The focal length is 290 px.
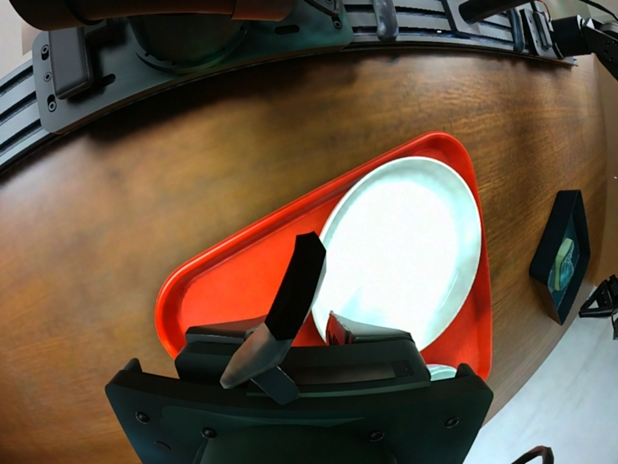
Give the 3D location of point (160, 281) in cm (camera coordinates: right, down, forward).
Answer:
(-10.3, 3.4, 17.9)

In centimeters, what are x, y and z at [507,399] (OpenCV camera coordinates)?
(48.3, 40.7, 49.1)

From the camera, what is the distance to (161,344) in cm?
18.6

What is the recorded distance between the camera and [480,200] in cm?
27.6

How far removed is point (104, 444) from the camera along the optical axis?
0.589 ft

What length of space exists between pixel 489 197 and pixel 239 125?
0.28 m

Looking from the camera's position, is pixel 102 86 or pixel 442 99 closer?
pixel 102 86

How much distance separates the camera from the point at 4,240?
0.409 ft

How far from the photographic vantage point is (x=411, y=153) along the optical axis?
0.724ft

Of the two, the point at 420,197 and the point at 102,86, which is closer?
the point at 102,86

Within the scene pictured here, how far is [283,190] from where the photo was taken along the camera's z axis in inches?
7.76

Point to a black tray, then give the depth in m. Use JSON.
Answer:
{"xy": [557, 307], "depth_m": 0.449}

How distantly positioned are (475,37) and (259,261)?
0.31 m

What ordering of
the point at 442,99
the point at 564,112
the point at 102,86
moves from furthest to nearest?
1. the point at 564,112
2. the point at 442,99
3. the point at 102,86

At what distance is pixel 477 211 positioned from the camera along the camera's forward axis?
239mm

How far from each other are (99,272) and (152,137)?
0.10 metres

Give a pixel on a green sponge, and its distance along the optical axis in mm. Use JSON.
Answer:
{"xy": [564, 259], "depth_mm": 365}

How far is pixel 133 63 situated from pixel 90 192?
88 millimetres

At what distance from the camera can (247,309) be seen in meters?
0.20
